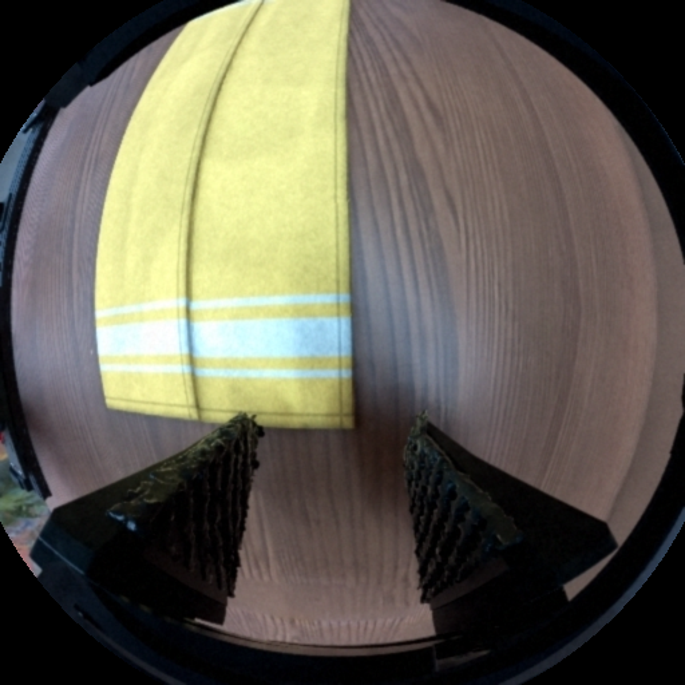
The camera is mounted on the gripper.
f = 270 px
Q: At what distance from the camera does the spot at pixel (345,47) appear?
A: around 110 mm
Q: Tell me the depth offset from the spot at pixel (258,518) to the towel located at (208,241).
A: around -22 mm
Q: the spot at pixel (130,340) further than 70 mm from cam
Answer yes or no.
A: yes
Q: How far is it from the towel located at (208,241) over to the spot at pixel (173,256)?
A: around 23 mm
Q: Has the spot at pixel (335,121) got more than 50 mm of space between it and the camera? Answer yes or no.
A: yes
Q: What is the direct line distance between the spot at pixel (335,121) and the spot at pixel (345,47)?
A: around 90 mm
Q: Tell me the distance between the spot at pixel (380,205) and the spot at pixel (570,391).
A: around 176 mm
